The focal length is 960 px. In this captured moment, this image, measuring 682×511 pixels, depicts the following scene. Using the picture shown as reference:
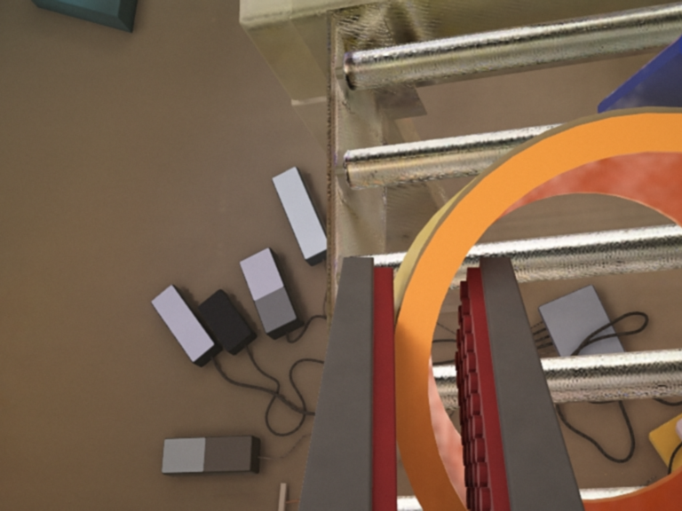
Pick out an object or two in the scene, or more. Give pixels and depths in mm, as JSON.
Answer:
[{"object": "rectangular electronic block", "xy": [268, 272], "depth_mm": 1320}, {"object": "long white-topped block", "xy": [293, 188], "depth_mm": 1358}]

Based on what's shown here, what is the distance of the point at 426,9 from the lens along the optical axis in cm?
62.6

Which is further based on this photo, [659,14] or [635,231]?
[659,14]

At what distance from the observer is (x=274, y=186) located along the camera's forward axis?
4.492ft

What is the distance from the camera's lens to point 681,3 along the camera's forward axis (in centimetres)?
55.6

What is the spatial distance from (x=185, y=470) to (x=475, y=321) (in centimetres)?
117.6

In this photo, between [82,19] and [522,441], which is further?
[82,19]

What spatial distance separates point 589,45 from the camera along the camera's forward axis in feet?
1.87

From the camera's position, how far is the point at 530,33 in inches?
22.69

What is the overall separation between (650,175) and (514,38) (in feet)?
1.43

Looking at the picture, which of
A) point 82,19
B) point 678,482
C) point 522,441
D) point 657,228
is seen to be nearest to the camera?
point 522,441

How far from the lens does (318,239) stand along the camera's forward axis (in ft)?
4.33

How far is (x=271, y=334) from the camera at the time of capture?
1296 mm

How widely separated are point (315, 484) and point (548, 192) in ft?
0.29

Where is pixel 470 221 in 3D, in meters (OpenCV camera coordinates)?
(0.019, -0.005, 0.138)

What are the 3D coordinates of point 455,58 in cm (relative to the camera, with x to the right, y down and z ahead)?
(7.0, -12.2, 58.8)

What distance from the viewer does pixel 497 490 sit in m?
0.11

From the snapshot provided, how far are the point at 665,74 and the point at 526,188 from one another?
0.110 feet
